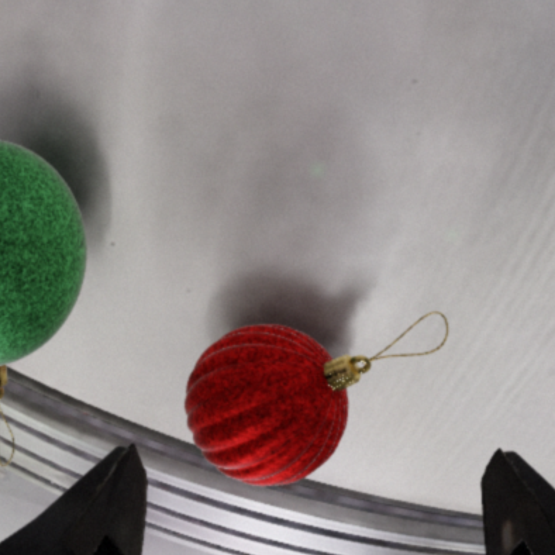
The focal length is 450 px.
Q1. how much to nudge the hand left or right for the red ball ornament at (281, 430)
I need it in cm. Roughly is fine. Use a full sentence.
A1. For the fingers to line up with the red ball ornament at (281, 430), the hand should shift 1 cm to the left.

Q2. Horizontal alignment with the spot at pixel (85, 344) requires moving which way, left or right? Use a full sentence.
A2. Relative to the end effector, the spot at pixel (85, 344) falls on the left.

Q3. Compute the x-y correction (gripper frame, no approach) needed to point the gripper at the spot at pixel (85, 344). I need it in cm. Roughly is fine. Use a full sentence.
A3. The alignment correction needed for the spot at pixel (85, 344) in gripper coordinates is 11 cm to the left and 4 cm down.

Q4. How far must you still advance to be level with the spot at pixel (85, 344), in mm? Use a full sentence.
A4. Ignoring sideways offset, the spot at pixel (85, 344) is ahead of the fingertips along the gripper's pointing direction by 90 mm.

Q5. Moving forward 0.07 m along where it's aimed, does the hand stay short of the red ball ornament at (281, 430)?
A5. nope

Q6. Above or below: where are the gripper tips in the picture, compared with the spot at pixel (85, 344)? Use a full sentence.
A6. The gripper tips appear below the spot at pixel (85, 344) in the picture.

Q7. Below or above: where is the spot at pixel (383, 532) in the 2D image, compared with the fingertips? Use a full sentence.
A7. The spot at pixel (383, 532) appears below the fingertips in the 2D image.

